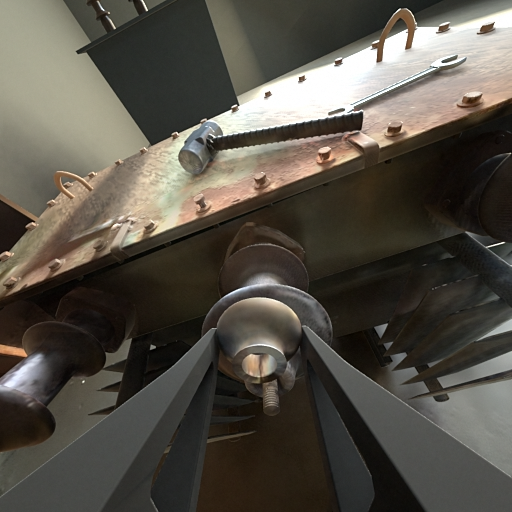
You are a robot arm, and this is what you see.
1. In order to align with the sledgehammer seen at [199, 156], should the arm translate left or right?
left
2. For the hand to aim right at the threaded metal stem, up or down according to its camera?
down
3. Along the approach axis, how far is the sledgehammer ahead of the jaws in centimeters? Round it. Just the number.
31
